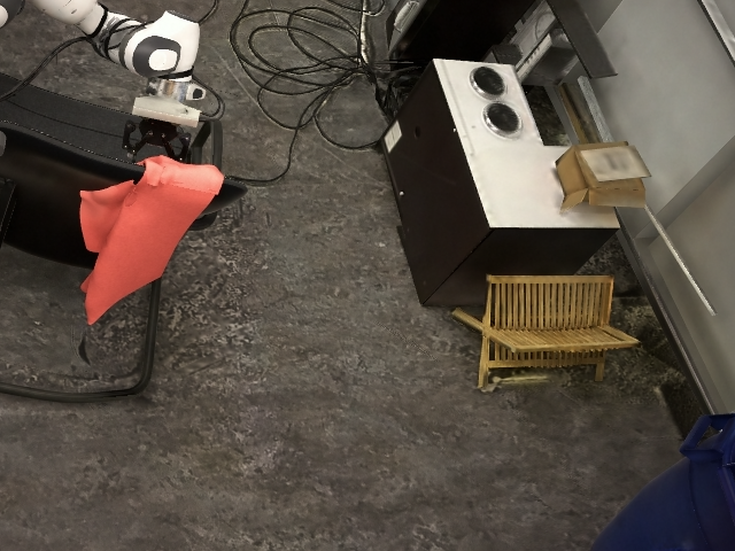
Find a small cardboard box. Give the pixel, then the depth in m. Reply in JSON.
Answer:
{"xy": [606, 165], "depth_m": 3.748}

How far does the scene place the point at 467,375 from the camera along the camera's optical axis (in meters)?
3.862

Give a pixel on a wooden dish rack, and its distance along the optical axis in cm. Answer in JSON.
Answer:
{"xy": [547, 326], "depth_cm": 392.0}

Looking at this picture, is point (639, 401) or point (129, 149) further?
point (639, 401)

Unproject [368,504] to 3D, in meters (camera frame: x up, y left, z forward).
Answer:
(-0.619, -0.002, 3.476)

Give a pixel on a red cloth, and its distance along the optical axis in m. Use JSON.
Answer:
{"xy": [117, 212], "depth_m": 2.599}

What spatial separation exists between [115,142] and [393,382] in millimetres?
1096

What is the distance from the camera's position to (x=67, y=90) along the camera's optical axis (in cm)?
379.7

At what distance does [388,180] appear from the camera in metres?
4.156

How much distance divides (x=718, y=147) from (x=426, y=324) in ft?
3.413

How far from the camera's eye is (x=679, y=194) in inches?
161.57

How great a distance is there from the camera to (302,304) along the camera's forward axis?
3.742 m

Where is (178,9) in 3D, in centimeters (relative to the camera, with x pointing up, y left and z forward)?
(86.1, 61.2, 416.6)

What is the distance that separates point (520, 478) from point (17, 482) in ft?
4.734

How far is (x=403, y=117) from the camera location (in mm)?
4026

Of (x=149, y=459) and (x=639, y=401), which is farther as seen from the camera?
(x=639, y=401)

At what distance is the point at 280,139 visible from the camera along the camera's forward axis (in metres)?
4.052

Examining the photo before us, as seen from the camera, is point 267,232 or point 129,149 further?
point 267,232

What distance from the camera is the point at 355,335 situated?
376.3 cm

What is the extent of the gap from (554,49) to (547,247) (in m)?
0.655

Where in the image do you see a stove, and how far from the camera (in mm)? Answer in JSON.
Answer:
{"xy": [445, 152], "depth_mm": 3807}
